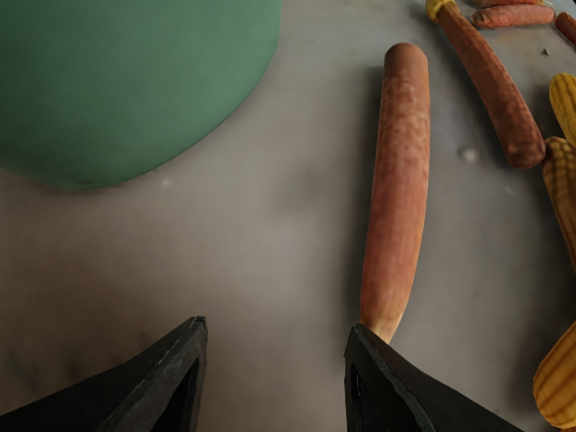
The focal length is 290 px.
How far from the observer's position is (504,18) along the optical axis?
0.570ft

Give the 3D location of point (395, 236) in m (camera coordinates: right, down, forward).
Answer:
(0.044, 0.008, 0.114)

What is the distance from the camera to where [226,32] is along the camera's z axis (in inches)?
4.06

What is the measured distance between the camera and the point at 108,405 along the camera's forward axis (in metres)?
0.04

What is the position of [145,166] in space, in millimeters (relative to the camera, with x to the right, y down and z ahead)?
(-76, -27, 142)

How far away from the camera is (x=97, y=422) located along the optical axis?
0.105 ft

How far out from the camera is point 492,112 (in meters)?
0.15

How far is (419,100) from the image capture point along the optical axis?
0.13m

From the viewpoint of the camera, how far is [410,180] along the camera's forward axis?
11.9 cm

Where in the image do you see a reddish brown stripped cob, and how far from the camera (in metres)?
(408, 138), 0.124 metres

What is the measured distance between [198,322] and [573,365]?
0.17m

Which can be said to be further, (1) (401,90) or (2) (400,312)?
(1) (401,90)

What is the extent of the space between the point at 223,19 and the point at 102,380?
0.404 feet

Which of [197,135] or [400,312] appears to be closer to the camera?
[400,312]

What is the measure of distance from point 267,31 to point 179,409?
6.72 inches

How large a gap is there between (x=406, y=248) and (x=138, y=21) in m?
0.13

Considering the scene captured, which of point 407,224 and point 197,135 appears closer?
point 407,224

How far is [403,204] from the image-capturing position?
116mm
